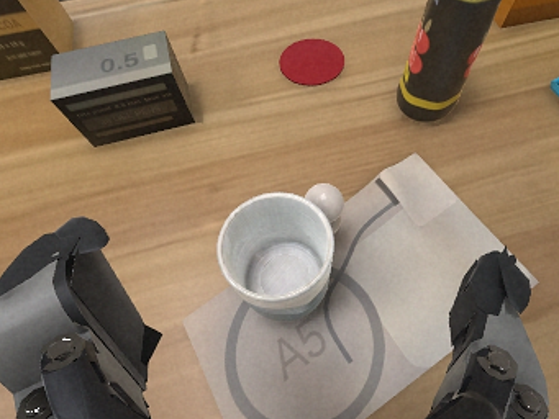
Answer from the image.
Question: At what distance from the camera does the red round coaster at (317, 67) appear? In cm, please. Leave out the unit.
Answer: 47

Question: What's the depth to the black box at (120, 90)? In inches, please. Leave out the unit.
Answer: 15

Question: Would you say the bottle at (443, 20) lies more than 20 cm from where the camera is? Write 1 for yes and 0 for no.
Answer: 1

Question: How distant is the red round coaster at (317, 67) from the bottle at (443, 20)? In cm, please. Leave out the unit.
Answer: 19

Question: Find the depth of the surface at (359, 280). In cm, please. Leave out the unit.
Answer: 32

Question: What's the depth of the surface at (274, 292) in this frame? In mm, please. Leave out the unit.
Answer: 316

